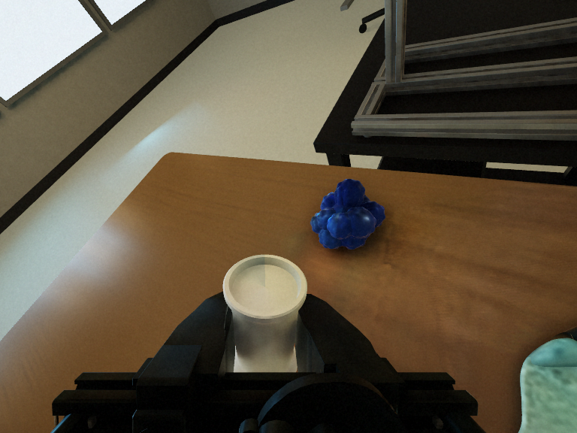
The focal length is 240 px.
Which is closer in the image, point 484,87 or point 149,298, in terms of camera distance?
point 149,298

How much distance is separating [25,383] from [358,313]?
0.289 m

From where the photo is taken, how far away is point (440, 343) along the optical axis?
0.133 metres

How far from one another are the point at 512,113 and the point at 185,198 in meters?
0.359

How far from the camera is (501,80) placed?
12.90 inches

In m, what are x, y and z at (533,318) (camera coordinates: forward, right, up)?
(0.129, 0.114, -0.048)

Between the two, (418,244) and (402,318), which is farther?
(418,244)

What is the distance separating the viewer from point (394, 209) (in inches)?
7.24

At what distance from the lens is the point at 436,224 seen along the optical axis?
0.554 feet

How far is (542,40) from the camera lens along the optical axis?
0.348 meters

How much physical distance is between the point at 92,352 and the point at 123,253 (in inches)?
3.80

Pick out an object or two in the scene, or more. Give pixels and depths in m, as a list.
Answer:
- blue bumpy toy (333,221): 0.157 m

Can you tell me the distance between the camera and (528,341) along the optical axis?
4.91 inches

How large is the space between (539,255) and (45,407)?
34.8cm

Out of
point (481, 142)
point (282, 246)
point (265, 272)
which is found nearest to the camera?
point (265, 272)

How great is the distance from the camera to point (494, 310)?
0.442 feet

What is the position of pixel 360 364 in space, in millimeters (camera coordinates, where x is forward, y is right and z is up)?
(61, 17, -36)

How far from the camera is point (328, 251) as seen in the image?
0.180m
